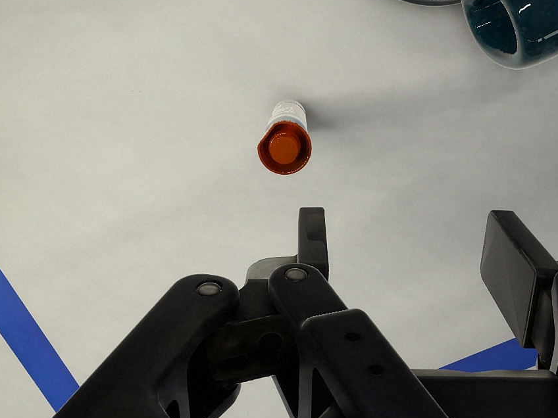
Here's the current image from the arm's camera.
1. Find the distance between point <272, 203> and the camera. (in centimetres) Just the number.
33.1
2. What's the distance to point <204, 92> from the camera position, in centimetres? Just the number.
31.4
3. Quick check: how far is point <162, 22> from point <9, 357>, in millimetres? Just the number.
222
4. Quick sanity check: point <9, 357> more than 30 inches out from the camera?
no
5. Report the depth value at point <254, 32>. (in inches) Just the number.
11.9
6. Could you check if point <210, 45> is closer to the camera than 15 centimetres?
no
